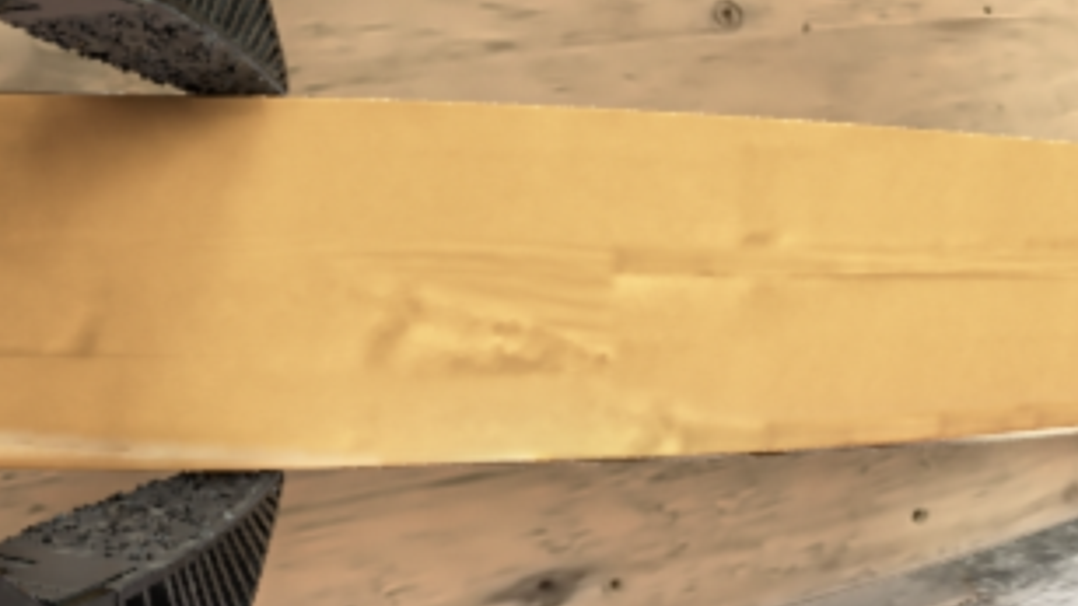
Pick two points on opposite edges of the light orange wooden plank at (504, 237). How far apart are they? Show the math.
Actual size ≈ 6.1 cm
Opposite edges: (504, 105), (504, 461)
Size in the image = 461 - 105 = 356 px
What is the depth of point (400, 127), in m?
0.18
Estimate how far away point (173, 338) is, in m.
0.17
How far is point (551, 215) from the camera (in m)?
0.19
